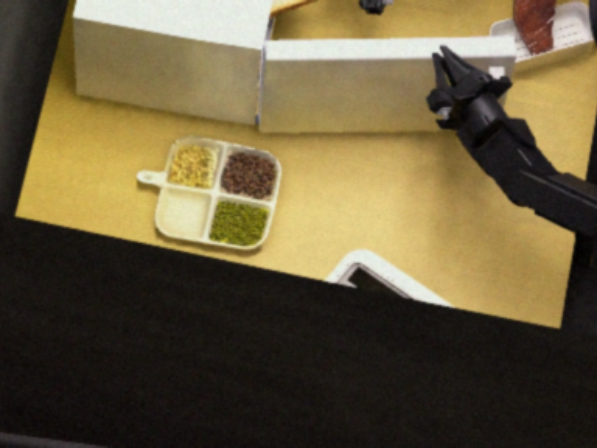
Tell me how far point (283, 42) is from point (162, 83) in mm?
227

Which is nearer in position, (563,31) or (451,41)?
(451,41)

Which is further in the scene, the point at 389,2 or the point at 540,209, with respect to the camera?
the point at 389,2

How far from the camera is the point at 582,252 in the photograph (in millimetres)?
4835

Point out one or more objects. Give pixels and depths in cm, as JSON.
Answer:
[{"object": "white divided plate", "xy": [196, 181], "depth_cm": 430.9}]

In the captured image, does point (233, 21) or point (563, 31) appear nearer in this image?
point (233, 21)

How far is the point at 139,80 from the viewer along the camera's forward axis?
4.279 meters

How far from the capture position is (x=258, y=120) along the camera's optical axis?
4.340 m

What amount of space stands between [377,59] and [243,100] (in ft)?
0.790

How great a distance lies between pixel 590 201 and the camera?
395.3cm

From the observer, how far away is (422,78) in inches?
165.23

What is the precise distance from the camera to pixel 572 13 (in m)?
4.440

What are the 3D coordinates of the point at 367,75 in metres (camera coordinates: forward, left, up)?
(4.182, -0.097, 0.208)

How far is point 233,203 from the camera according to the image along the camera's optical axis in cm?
430.0

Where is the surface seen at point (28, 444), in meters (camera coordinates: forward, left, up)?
(2.808, 0.254, -0.207)

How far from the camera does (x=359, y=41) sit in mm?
4144

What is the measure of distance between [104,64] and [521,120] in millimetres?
621

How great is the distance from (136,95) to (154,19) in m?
0.209
